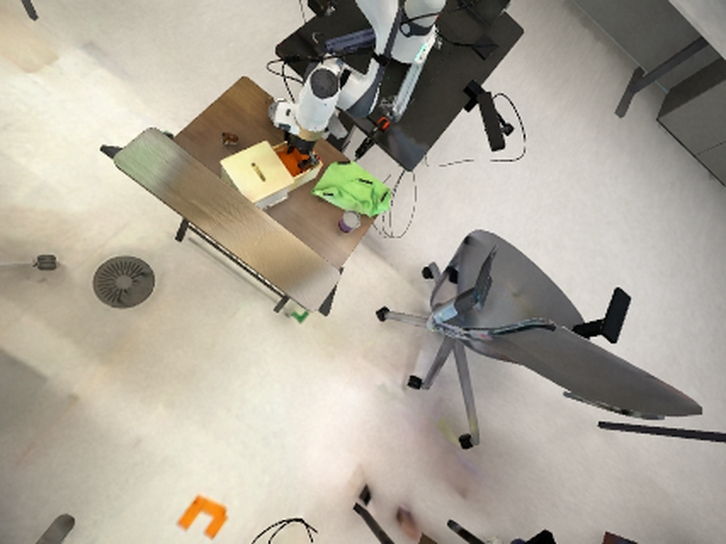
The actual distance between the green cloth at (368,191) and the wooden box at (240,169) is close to 0.43 meters.
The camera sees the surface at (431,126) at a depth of 1.44 meters.
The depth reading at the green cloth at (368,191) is 1.34 meters.
